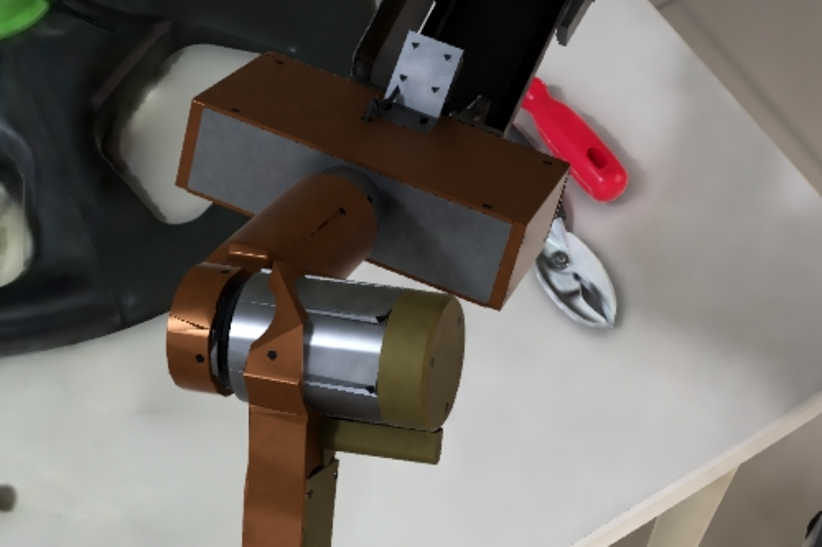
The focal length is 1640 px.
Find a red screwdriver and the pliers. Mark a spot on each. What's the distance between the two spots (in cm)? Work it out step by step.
Red screwdriver: pixel (585, 152), depth ≈ 108.1 cm
Pliers: pixel (555, 272), depth ≈ 105.9 cm
Offset in the image plane ≈ 8.2 cm
Depth offset = 108.1 − 105.9 = 2.2 cm
Total distance = √(offset in the image plane² + depth offset²) = √(8.2² + 2.2²) = 8.5 cm
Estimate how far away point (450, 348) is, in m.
0.572
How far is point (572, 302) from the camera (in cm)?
104.9
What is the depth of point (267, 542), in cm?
57.8
